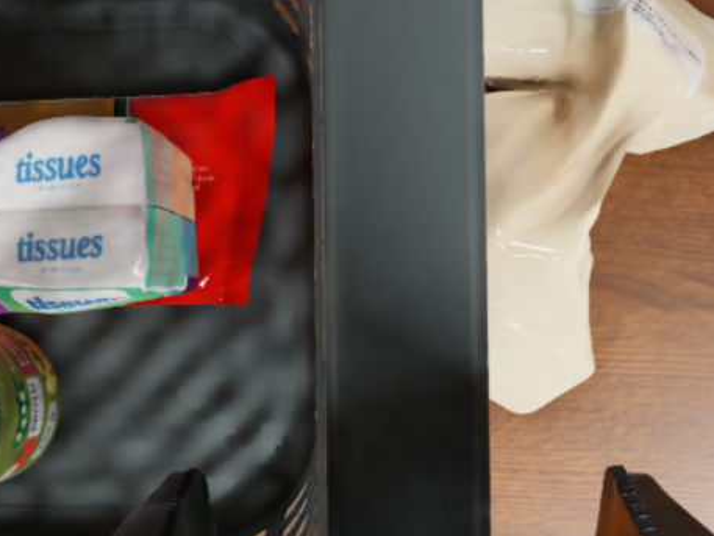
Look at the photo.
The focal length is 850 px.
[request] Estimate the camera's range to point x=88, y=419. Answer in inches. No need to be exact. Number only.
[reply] 14
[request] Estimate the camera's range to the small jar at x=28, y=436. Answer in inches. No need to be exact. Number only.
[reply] 13
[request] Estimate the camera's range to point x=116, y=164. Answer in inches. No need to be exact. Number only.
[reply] 10
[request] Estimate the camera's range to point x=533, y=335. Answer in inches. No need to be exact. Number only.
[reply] 13
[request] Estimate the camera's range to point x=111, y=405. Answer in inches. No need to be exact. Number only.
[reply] 14
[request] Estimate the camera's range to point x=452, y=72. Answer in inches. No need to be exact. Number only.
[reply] 4
